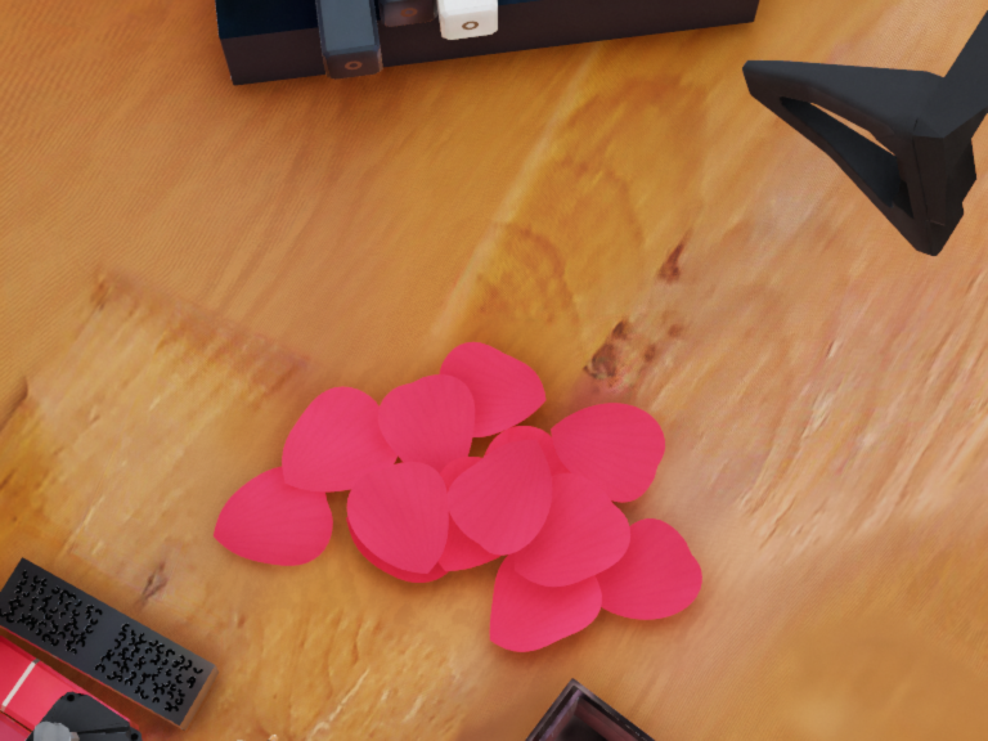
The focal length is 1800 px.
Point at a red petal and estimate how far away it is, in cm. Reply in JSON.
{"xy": [520, 470], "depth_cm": 62.0}
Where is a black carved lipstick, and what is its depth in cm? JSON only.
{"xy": [165, 673], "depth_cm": 59.0}
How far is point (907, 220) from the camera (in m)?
0.542
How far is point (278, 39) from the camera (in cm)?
65.4
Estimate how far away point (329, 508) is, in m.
0.627
